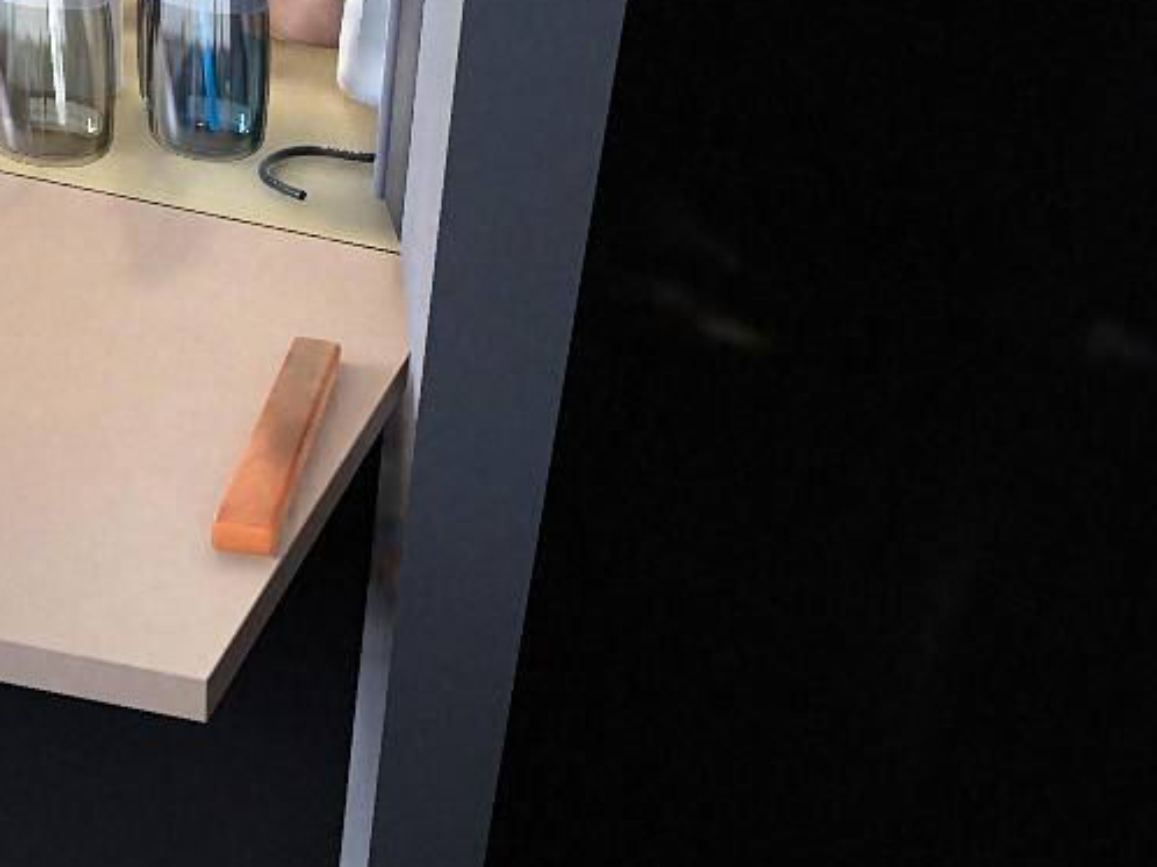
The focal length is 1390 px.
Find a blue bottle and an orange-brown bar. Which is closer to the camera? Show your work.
Blue bottle: at (205, 56), depth: about 80.4 cm
Orange-brown bar: at (245, 521), depth: about 49.7 cm
Comparison: 49.7 < 80.4
Answer: orange-brown bar
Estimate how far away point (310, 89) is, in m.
1.016
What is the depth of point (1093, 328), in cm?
81.2
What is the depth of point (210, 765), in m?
0.979
